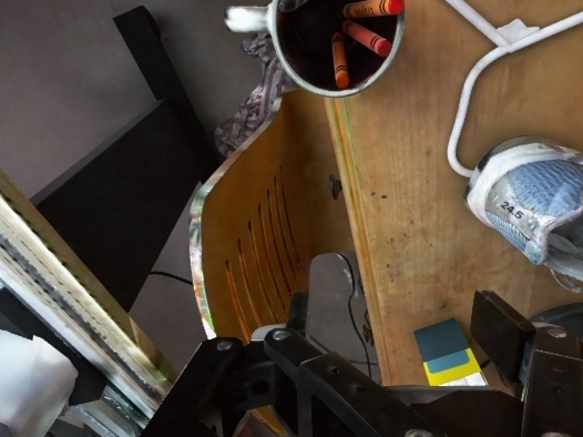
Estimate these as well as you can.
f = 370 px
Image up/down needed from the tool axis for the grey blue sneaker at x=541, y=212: Up
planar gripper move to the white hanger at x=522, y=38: Right by 125 millimetres, up by 145 millimetres
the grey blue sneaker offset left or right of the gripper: Right by 133 millimetres
